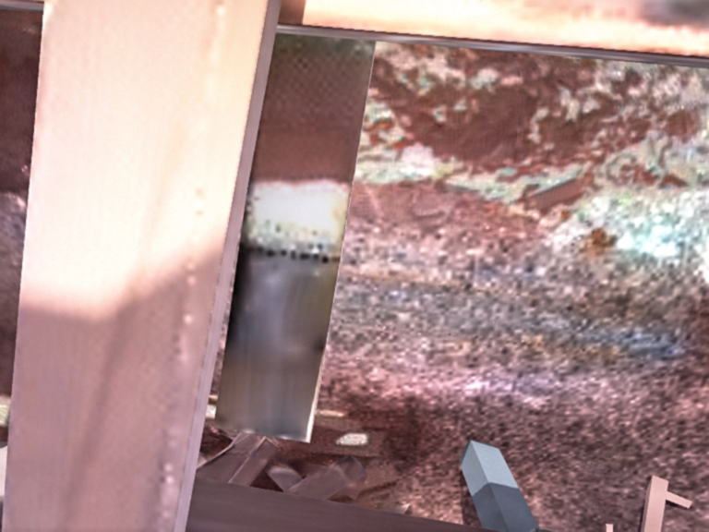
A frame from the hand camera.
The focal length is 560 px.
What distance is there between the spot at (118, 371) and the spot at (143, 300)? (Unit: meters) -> ~0.018 meters
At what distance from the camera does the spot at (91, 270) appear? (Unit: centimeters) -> ~12.4 centimeters
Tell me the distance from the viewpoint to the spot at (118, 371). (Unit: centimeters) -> ~12.8 centimeters
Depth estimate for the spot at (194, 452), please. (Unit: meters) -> ~0.139 meters
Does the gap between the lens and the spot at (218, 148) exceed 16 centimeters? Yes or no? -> no
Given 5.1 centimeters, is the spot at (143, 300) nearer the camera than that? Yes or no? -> no
